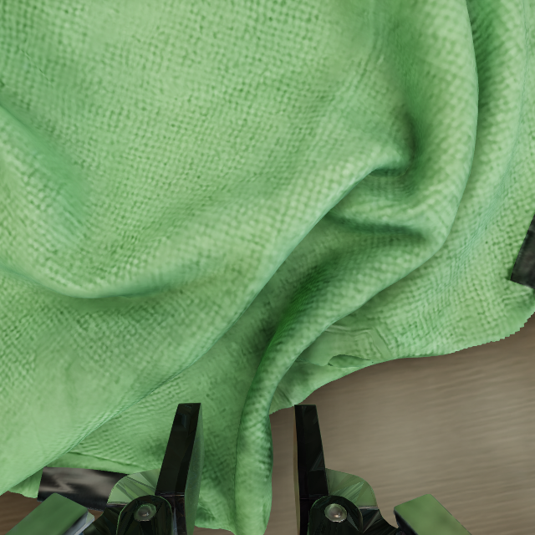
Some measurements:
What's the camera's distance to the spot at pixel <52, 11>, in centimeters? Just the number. 13.5
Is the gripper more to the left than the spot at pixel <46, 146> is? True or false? False
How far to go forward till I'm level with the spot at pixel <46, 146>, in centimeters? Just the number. 1.2
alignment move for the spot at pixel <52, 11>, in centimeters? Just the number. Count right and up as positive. [-5.1, 12.0]
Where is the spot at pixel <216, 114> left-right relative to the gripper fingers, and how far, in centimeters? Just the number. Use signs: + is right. -0.9
